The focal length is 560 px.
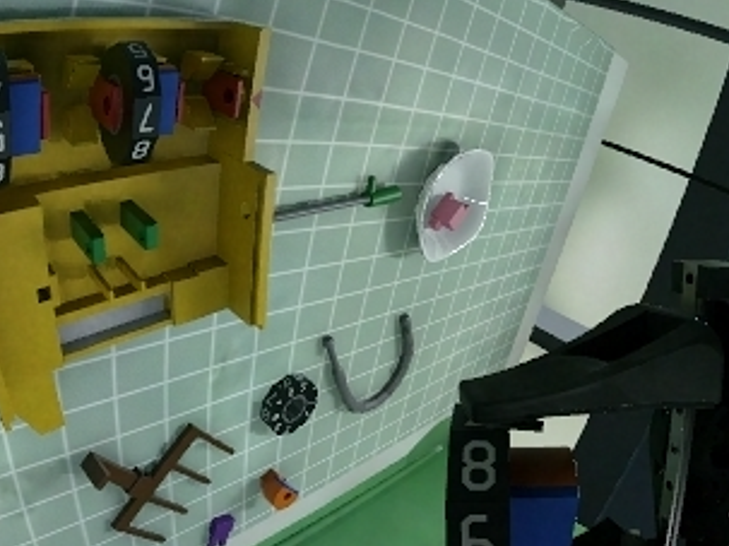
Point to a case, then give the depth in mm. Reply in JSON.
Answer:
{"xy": [164, 222], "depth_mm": 351}

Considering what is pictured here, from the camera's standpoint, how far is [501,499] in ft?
0.41

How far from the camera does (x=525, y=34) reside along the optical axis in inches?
23.47

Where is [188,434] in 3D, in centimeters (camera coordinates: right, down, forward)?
(-16.0, 13.9, 46.5)

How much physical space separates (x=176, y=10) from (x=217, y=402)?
331 millimetres

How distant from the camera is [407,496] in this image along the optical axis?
808 mm

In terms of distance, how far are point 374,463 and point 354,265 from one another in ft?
1.19

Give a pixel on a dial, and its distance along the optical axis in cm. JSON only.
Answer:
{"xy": [479, 484], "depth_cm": 12.8}

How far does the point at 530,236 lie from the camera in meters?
0.86

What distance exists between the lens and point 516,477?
0.14 m

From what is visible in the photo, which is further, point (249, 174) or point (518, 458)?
point (249, 174)

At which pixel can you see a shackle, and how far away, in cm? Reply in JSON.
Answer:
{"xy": [405, 333], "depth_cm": 67.3}

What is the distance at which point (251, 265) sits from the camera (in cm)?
36.3

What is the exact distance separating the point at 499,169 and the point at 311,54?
36.1cm

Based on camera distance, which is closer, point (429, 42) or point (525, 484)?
point (525, 484)

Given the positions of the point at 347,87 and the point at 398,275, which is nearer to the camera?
the point at 347,87

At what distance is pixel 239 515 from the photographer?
23.04 inches

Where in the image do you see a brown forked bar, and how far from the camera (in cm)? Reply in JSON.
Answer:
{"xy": [140, 494], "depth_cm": 44.0}

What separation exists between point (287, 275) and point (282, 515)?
34.3 cm

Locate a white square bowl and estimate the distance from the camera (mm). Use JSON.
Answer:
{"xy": [470, 184], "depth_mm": 629}

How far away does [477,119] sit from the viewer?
1.985 ft

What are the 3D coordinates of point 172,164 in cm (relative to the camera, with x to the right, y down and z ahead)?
(-12.8, -6.8, 34.6)
